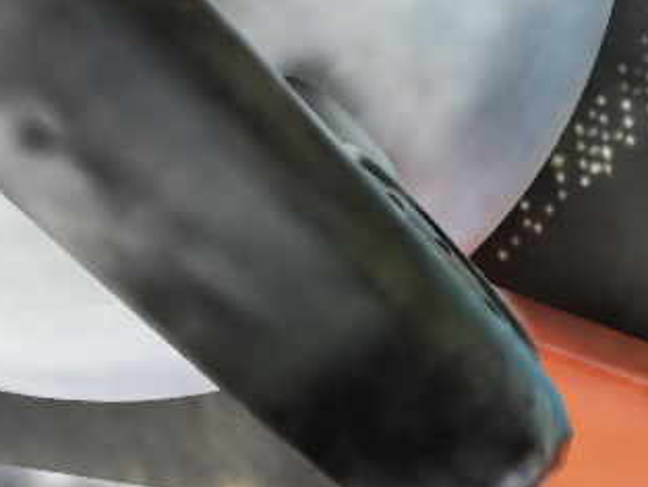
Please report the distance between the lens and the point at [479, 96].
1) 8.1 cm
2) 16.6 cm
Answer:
2
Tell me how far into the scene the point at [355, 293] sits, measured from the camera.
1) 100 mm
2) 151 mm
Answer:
1
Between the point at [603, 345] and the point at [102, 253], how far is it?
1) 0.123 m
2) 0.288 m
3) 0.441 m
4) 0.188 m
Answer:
1
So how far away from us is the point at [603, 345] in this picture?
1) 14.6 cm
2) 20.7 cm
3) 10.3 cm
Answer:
2
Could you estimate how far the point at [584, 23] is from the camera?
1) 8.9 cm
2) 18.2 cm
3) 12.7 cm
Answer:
2
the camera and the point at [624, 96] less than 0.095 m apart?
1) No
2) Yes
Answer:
1
